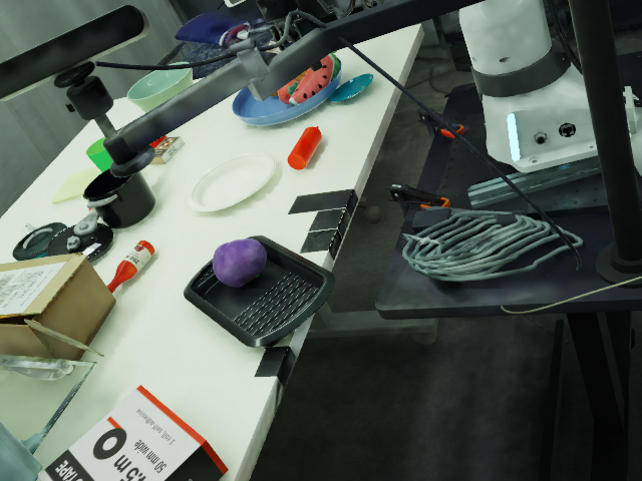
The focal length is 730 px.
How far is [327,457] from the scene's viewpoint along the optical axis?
5.844ft

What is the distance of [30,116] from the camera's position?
209.6cm

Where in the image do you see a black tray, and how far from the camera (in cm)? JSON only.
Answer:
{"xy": [290, 288], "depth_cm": 104.4}

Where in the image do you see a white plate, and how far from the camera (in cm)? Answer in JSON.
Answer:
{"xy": [235, 170], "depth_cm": 140.0}

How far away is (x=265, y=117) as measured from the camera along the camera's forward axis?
57.45 inches

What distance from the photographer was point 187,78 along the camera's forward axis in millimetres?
1677

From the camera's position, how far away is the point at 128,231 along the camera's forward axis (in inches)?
54.11

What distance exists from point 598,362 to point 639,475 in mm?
305

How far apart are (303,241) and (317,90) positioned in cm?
45.3

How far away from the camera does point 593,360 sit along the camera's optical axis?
1331 millimetres

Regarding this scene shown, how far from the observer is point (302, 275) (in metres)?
1.044

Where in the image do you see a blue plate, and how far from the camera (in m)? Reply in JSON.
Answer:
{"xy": [264, 114], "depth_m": 1.544}

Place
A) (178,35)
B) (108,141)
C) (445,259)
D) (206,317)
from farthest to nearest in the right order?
(178,35) > (206,317) > (445,259) > (108,141)

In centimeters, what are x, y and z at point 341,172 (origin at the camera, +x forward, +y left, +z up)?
(124.8, -3.5, 11.5)

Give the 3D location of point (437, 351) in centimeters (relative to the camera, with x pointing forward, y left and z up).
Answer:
(191.4, -30.5, -29.0)

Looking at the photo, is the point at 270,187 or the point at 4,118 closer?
the point at 270,187

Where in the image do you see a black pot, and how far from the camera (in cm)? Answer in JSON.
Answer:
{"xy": [134, 205], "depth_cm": 136.2}

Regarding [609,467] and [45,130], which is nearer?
[609,467]

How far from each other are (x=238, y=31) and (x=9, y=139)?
73.4cm

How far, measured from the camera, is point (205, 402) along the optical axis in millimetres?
931

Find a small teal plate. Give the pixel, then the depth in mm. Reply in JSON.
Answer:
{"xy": [351, 85], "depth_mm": 1492}

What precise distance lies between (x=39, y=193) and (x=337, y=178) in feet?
2.674
